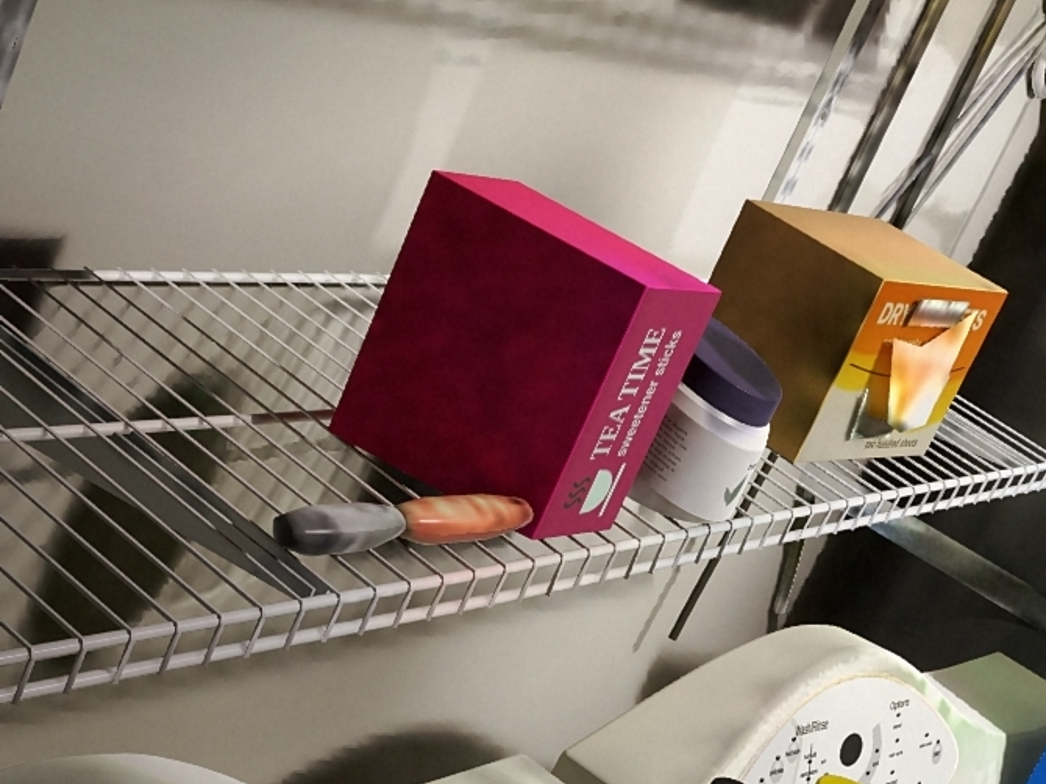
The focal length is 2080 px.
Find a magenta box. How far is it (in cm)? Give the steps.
Position in the image: (473, 350)
Opposite edges: (382, 293), (660, 424)
Apparent span = sqrt((660 - 382)^2 + (424 - 293)^2) = 307 px
Actual span: about 16.2 cm
Depth = focal length * actual span / apparent span = 2080 * 16.2 / 307 = 109.8 cm
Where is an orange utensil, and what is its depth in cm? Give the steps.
Position in the image: (430, 511)
Opposite edges: (462, 495), (465, 541)
Apparent span = sqrt((465 - 462)^2 + (541 - 495)^2) = 46 px
Actual span: about 2.3 cm
Depth = focal length * actual span / apparent span = 2080 * 2.3 / 46 = 104.0 cm
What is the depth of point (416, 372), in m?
1.064
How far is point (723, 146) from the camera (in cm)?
166.2
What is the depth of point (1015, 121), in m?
2.087
